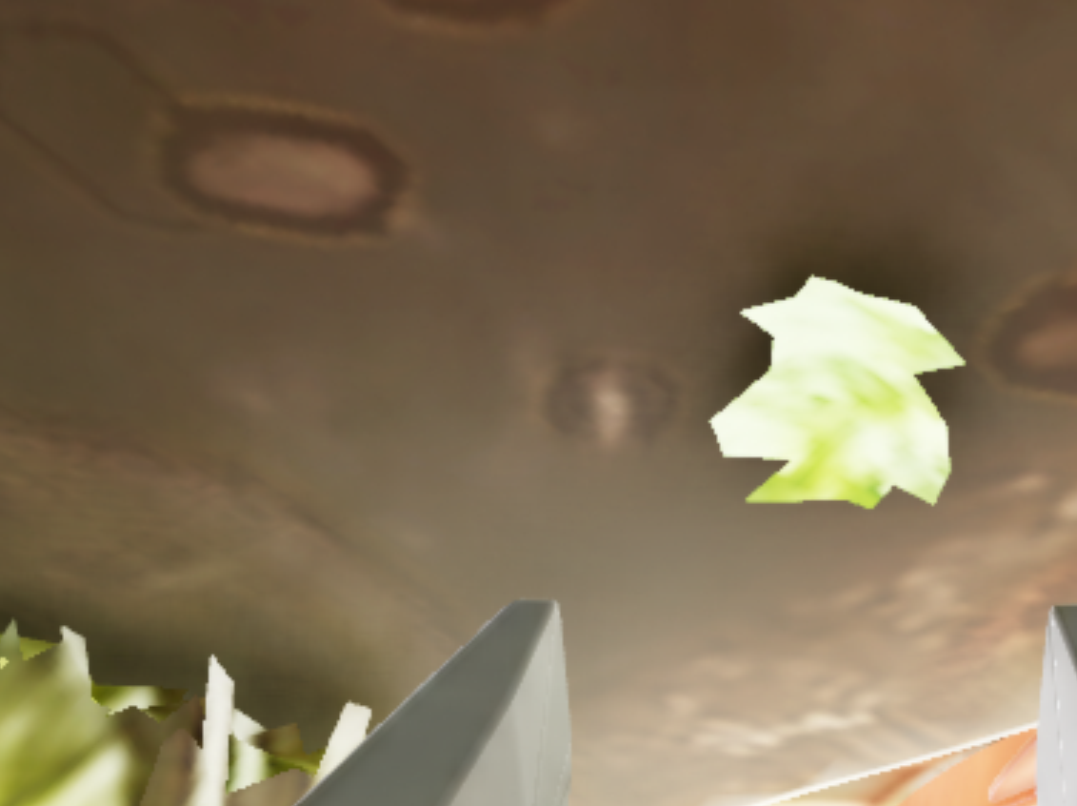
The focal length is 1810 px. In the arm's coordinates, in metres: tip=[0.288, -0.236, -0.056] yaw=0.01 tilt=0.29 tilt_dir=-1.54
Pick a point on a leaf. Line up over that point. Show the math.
Leaf: pixel (887, 421)
Going straight down, the gripper lands at: (803, 494)
Gap right in the image ≈ 0.005 m
Gap up in the image ≈ 0.007 m
Image right, in the arm's axes = (cos(yaw), sin(yaw)) = (cos(0.01), sin(0.01)) = (1.000, 0.010)
Image up, in the arm's axes = (-sin(yaw), cos(yaw)) = (-0.010, 1.000)
Move = gap right × image right + gap up × image up = 0.005 × (1.000, 0.010) + 0.007 × (-0.010, 1.000) = (0.005, 0.007) m
Target = tip + move = (0.288, -0.236) + (0.005, 0.007) = (0.293, -0.229) m
Distance to move = √(0.005² + 0.007²) = 0.009 m
Lined up before the move (within 0.02 m)? 0.009 < 0.02, so yes
